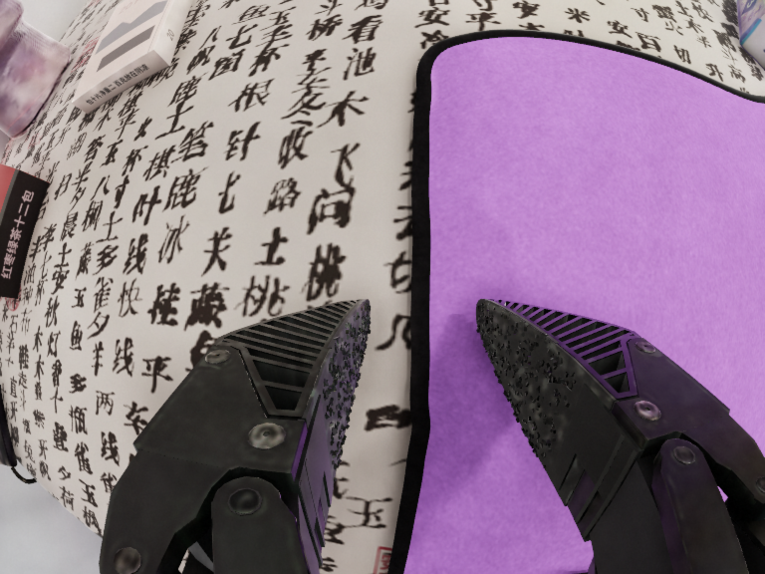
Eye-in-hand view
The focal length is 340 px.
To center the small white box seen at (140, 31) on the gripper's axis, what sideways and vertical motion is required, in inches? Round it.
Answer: Left by 7 in and up by 7 in.
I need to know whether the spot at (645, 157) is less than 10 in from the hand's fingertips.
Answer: Yep.
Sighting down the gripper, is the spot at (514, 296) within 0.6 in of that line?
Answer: Nope.
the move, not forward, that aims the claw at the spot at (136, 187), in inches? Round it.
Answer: Left by 6 in and up by 2 in.
